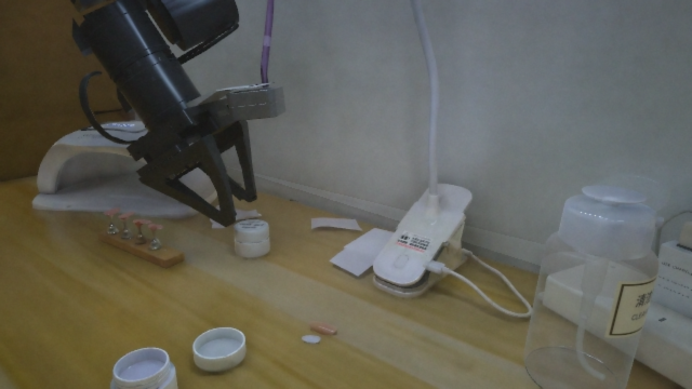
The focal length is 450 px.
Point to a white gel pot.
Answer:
(253, 235)

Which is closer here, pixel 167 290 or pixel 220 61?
pixel 167 290

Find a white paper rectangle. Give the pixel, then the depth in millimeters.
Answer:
[345,223], 515 millimeters

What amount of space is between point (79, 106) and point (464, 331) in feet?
2.263

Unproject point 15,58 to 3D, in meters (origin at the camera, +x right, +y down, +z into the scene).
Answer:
(-0.470, -0.193, 0.639)

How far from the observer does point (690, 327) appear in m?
0.283

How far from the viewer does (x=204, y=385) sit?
27.1 cm

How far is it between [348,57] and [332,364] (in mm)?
331

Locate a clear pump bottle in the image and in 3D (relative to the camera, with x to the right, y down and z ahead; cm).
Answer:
[583, 311], at (12.8, 6.3, 24.3)

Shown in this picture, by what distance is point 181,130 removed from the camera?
362 mm

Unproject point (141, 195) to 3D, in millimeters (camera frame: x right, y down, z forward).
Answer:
(-269, 1, 591)

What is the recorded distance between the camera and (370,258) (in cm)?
41.4

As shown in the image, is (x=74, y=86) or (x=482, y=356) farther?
(x=74, y=86)

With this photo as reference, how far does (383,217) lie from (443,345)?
0.708 feet

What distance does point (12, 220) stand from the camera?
1.711 feet

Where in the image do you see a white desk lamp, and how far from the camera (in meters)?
(430, 223), 0.401 meters

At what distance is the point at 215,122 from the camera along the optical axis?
39.7 cm

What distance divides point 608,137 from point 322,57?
11.98 inches

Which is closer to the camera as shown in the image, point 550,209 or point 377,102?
point 550,209

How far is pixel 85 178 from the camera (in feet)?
2.087

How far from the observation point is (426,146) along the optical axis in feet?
1.515
